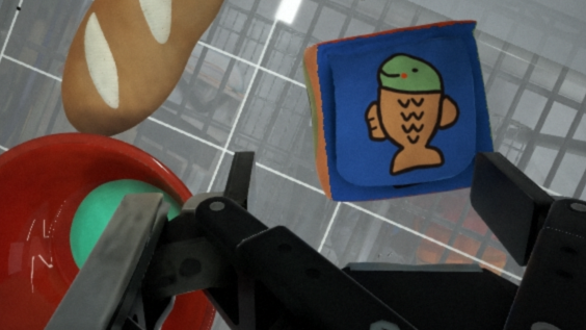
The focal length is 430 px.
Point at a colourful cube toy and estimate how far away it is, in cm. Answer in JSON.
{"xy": [400, 118], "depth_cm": 18.8}
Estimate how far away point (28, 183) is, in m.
0.269
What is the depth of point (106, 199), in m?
0.237
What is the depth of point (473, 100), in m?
0.190
